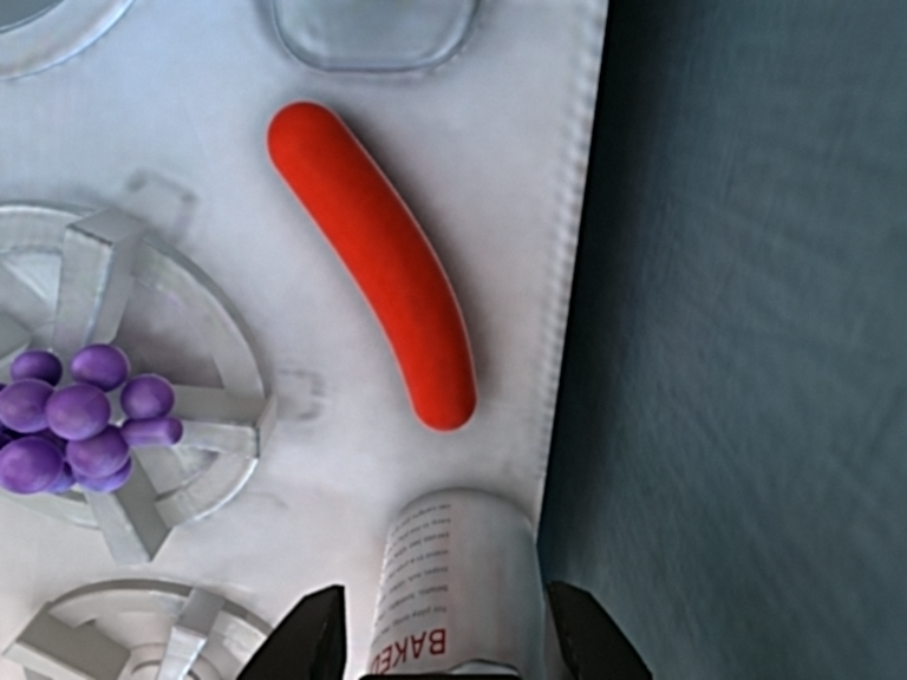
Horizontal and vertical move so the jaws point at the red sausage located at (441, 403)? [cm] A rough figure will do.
Left 0 cm, then up 5 cm.
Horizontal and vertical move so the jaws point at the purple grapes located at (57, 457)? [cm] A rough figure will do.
Left 12 cm, then up 4 cm.
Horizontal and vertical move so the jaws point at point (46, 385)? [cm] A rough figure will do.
Left 12 cm, then up 6 cm.
